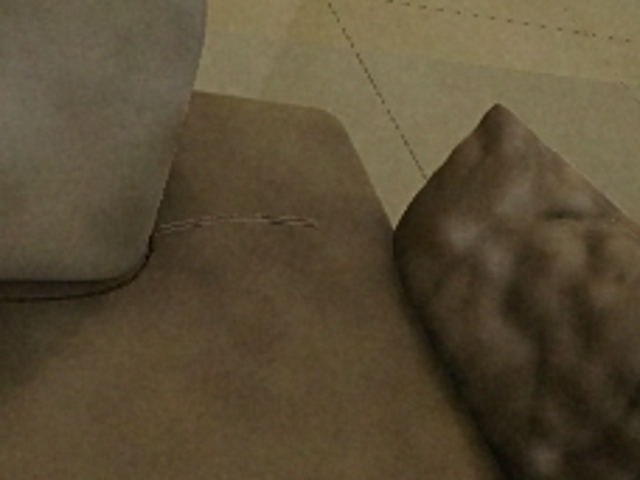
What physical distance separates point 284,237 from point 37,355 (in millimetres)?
177

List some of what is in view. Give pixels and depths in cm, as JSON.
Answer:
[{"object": "pillow", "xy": [576, 363], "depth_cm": 55.7}]

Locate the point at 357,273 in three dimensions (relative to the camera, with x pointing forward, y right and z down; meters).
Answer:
(0.633, 0.025, 0.020)

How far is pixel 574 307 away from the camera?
56.9cm

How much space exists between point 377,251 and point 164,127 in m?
0.20

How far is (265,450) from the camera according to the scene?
1.654 ft

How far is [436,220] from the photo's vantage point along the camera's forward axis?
64.0cm

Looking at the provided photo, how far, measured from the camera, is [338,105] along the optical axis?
4.754ft

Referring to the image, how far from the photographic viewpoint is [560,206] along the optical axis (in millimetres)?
598

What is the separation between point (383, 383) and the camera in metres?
0.58

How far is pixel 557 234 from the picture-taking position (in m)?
0.59

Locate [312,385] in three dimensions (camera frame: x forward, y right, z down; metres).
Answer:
(0.548, -0.002, 0.076)

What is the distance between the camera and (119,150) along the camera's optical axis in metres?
0.49
